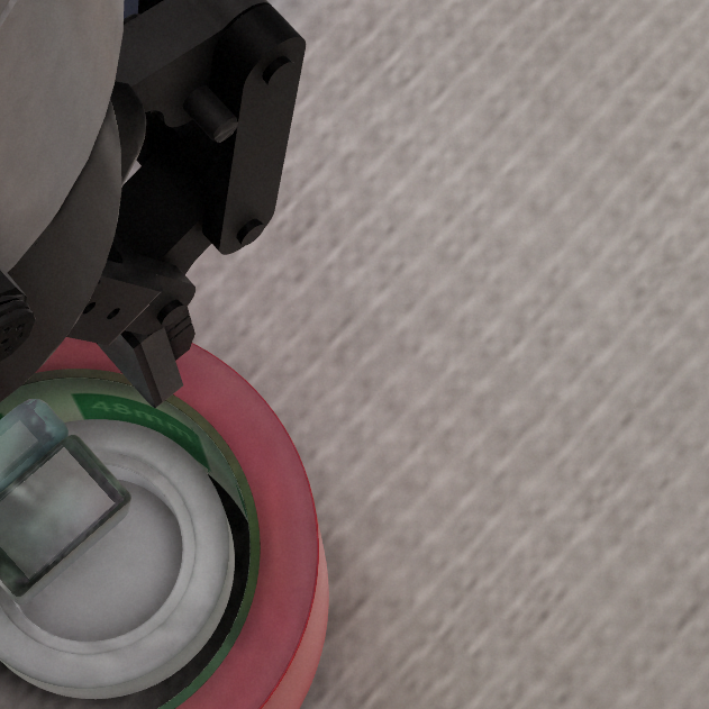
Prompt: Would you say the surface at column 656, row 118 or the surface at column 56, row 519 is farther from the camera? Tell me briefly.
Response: It's the surface at column 656, row 118.

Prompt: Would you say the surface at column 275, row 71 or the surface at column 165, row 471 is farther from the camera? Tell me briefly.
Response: It's the surface at column 165, row 471.

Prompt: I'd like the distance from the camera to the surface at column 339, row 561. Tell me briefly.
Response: Estimated at 48.8 cm.

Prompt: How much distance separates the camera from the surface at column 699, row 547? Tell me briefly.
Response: The surface at column 699, row 547 sits about 48.6 cm away.

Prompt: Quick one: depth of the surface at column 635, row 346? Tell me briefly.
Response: Looks like 50.2 cm.

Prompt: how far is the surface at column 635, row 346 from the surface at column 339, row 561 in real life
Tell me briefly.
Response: roughly 8.5 cm

